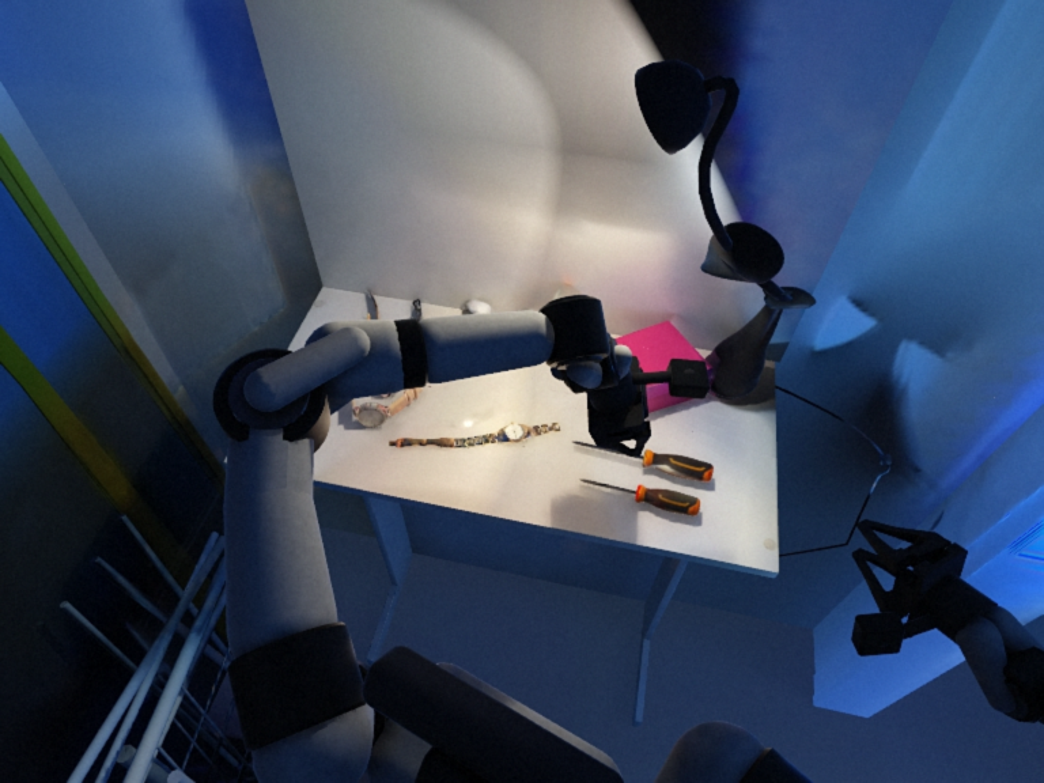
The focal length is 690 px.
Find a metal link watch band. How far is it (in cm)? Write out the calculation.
Position in the image: (525, 431)
Edges: (389, 444), (559, 428)
Apparent span = √((559 − 389)² + (444 − 428)²) = 171 px
Physical span ≈ 25.3 cm
Depth = focal length × physical span / apparent span = 690 × 25.3 / 171 = 102.1 cm
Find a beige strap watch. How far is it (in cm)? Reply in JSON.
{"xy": [366, 416], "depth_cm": 101.1}
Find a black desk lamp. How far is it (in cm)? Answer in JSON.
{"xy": [742, 258], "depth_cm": 83.4}
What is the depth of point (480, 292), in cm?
114.4
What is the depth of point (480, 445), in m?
1.014
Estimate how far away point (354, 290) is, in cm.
120.4
